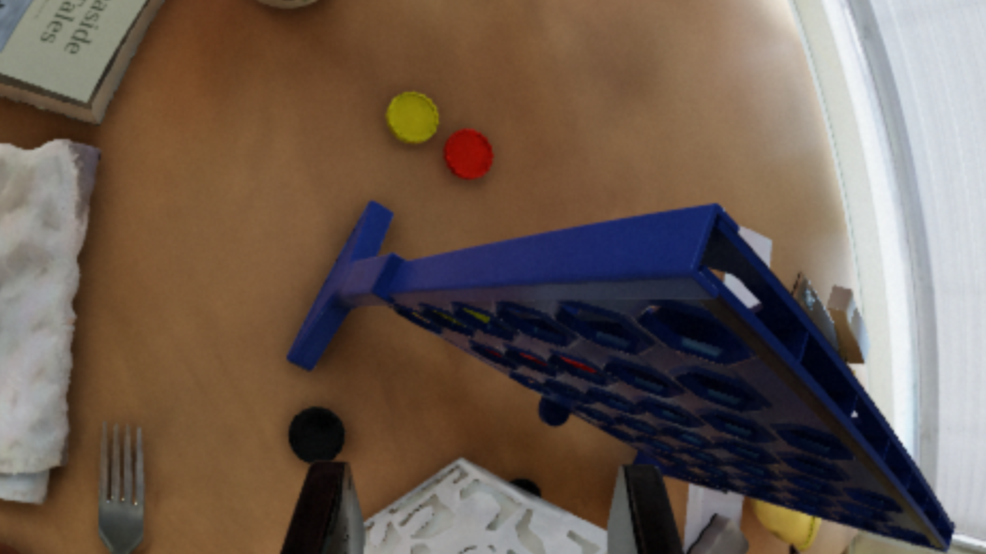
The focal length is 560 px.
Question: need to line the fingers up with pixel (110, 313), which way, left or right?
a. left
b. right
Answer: a.

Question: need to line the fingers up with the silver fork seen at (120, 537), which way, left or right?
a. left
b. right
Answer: a.

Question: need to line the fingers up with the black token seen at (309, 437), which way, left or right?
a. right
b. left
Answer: b.

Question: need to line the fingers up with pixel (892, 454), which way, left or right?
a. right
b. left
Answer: a.

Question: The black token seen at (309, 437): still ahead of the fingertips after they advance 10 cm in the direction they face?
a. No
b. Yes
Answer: b.

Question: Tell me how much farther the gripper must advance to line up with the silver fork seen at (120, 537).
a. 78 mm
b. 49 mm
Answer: a.

